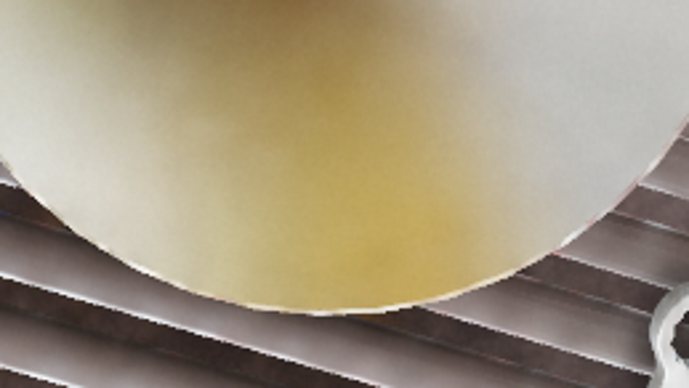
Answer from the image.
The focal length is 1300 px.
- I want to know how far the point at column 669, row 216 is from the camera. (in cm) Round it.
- Close to 29 centimeters.
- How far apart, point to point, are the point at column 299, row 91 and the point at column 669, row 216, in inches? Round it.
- They're about 6 inches apart.
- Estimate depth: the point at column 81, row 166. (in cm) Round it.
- Depth: 15 centimeters.
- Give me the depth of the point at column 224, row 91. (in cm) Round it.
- The depth is 15 centimeters.
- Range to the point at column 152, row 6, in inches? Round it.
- The depth is 6 inches.
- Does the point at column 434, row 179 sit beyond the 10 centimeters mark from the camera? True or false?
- true
